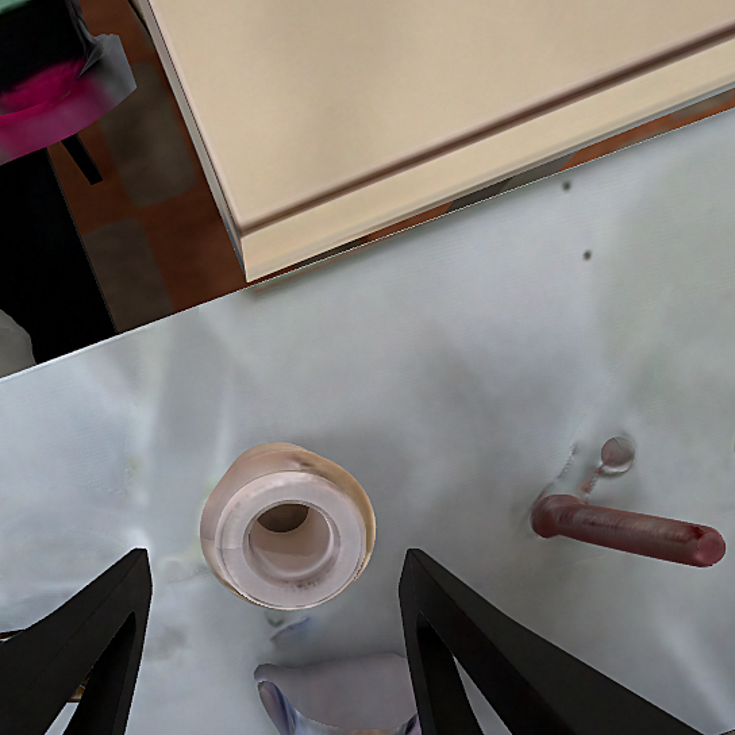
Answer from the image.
Tell me the distance between the beige thread cone seen at (x=287, y=518) and the dull red spool pin seen at (x=569, y=523).
I get 0.12 m.

Now determine: the dull red spool pin seen at (x=569, y=523) or the beige thread cone seen at (x=287, y=518), which is farther from the camera?
The dull red spool pin, it's more distant.

closest to cam between the point at (x=46, y=158) and the point at (x=261, y=677)?
Looks like the point at (x=261, y=677).

How distant is the point at (x=38, y=281) from the point at (x=22, y=222)?
About 0.06 m.

Given 1 m, is the point at (x=22, y=222) nearer the camera than that?
Yes.

Can you tell how far the point at (x=264, y=508) is from the camera?
0.08 m.

